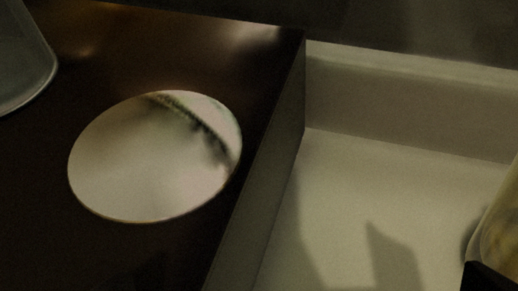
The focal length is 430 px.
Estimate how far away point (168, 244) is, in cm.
14.7
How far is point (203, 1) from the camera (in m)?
0.253
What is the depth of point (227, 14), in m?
0.256
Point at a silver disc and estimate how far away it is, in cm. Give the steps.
Location: (147, 158)
Endpoints: (68, 183), (242, 131)
Apparent size = √((242 − 68)² + (183 − 131)²) = 182 px
True size ≈ 6.9 cm
Depth = focal length × true size ÷ apparent size = 430 × 6.9 ÷ 182 = 16.3 cm
